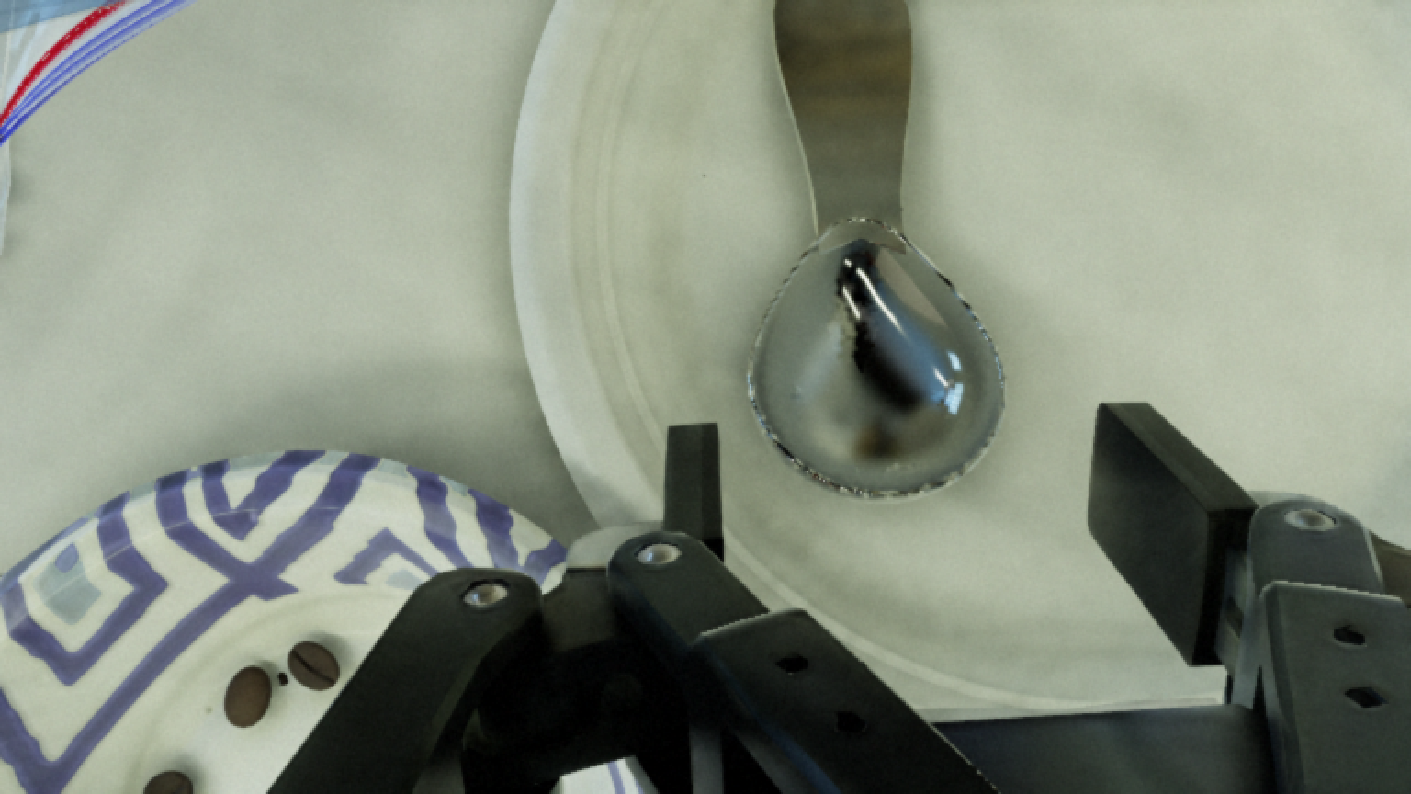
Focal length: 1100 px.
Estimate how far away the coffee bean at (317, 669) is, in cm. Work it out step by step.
Actual span ≈ 1.1 cm
Edge pixels: (294, 646), (333, 685)
Span in pixels = √((333 - 294)² + (685 - 646)²) = 55 px
Depth = focal length × actual span / span in pixels = 1100 × 1.1 / 55 = 22.0 cm
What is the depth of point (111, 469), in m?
0.229
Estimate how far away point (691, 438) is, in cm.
15.6
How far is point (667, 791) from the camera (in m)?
0.118
